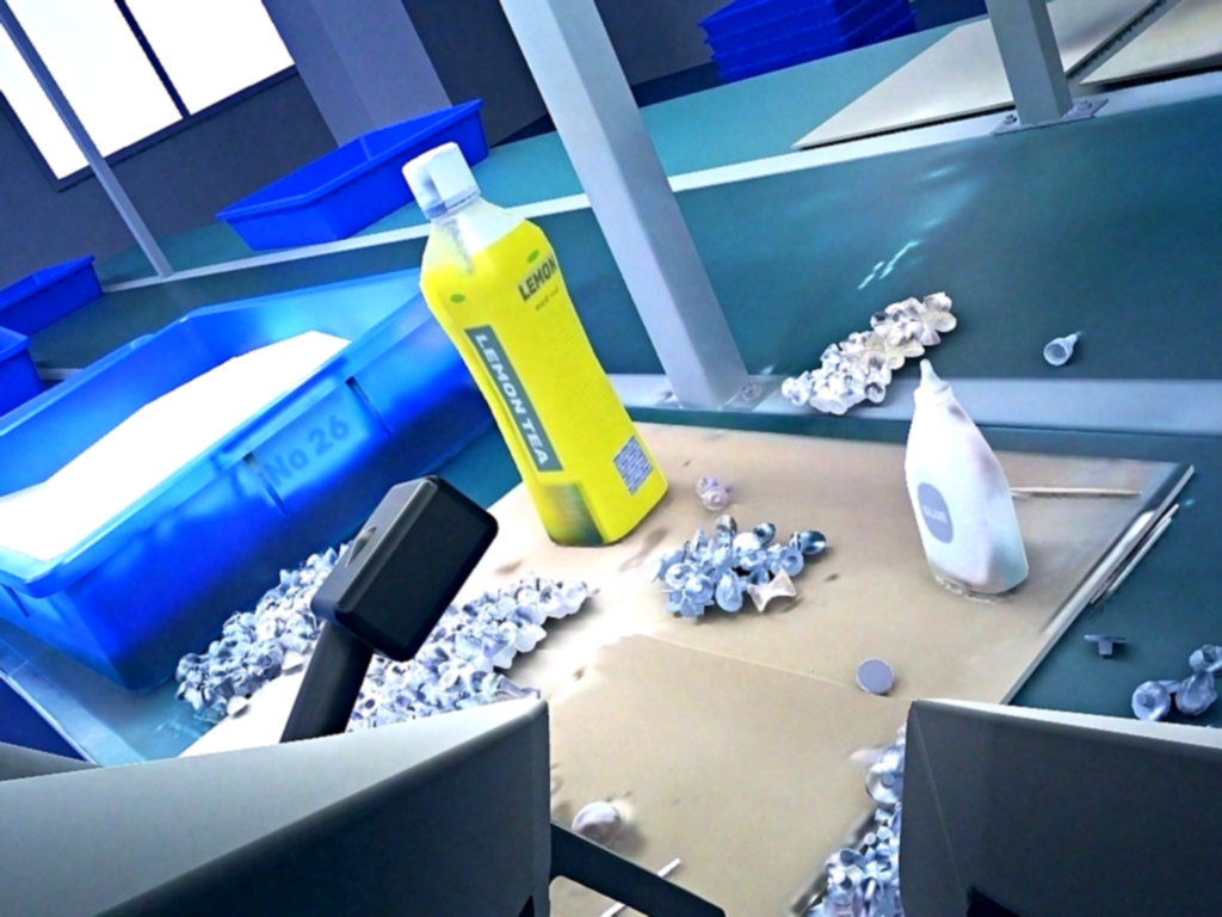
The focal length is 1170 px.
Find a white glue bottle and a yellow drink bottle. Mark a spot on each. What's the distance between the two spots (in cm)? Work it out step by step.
White glue bottle: pixel (961, 522), depth: about 46.4 cm
Yellow drink bottle: pixel (559, 379), depth: about 62.7 cm
Difference in the image plane: about 18.0 cm
Depth difference = 62.7 - 46.4 = 16.3 cm
Distance = sqrt(difference in the image plane^2 + depth difference^2) = sqrt(18.0^2 + 16.3^2) = 24.3 cm
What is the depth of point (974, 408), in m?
0.625
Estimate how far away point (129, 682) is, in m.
0.768
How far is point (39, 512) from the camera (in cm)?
121.1
